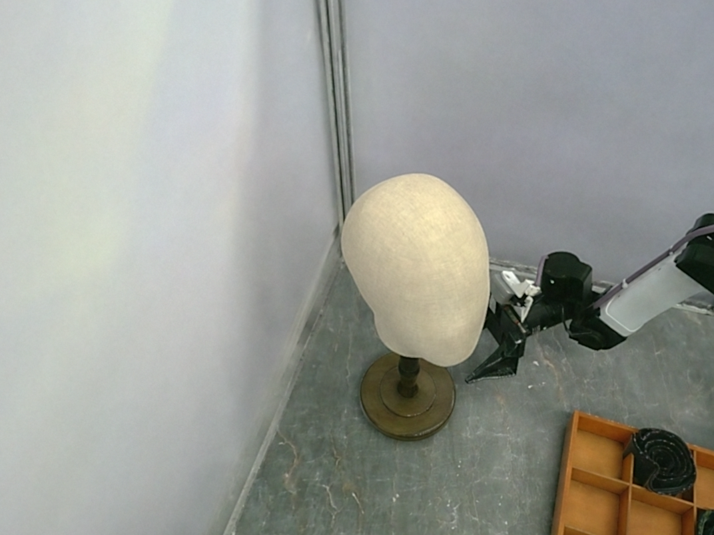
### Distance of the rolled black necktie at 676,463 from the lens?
85.5 centimetres

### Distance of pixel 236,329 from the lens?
85.5 centimetres

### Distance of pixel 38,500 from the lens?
51.4 centimetres

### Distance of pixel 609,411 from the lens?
96.3 centimetres

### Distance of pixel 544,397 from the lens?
98.3 centimetres

